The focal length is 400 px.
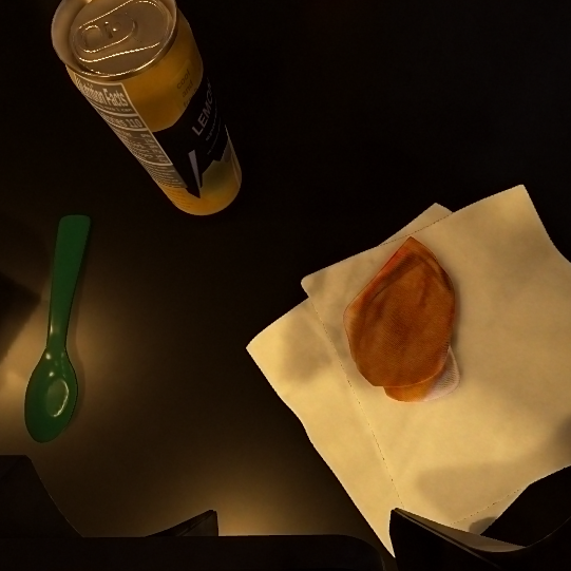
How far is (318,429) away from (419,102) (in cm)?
24.7

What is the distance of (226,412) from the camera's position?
0.262 metres

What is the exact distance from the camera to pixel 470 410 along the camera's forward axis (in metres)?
0.249

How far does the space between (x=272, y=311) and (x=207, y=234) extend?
7.4 centimetres

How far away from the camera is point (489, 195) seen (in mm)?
281

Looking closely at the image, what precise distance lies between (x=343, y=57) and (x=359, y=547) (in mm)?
346

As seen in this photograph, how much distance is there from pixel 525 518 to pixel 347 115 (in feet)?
0.955

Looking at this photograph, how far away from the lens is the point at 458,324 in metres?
0.261

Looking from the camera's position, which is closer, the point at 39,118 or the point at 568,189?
the point at 568,189

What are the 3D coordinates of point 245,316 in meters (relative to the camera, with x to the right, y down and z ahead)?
(-0.027, 0.021, 0.274)

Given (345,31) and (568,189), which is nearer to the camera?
(568,189)

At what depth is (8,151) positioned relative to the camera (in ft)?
1.035

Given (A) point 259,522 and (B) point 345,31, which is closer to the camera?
(A) point 259,522

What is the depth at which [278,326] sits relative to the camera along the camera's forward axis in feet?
0.873

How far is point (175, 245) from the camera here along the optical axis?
0.948ft

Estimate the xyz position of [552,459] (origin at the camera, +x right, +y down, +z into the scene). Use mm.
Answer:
(159, 103, 236)

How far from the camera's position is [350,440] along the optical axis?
0.247 m
